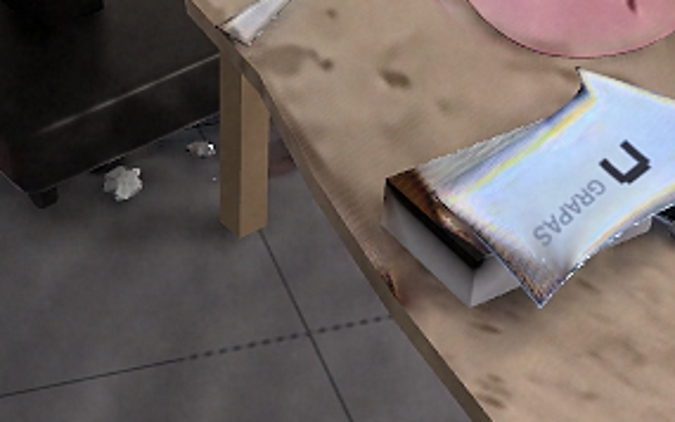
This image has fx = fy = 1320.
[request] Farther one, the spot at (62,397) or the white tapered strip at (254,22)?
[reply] The spot at (62,397).
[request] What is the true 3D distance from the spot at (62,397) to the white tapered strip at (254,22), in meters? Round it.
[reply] Approx. 1.1 metres.
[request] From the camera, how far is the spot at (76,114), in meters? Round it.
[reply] Approx. 2.3 metres.
